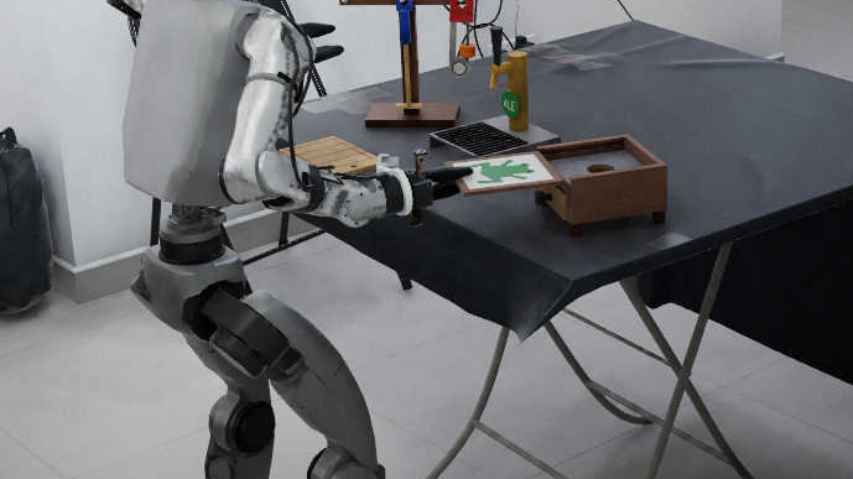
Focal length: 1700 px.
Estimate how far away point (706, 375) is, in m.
3.64
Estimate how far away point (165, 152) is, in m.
2.30
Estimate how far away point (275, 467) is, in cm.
331.8
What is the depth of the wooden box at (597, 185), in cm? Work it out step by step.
Actual size ≈ 18.7 cm
Endpoints: (535, 194), (667, 176)
Size in pixels = sqrt((667 - 535)^2 + (194 - 176)^2) = 133 px
Depth = focal length * actual size / size in pixels = 1700 * 18.7 / 133 = 239.0 cm
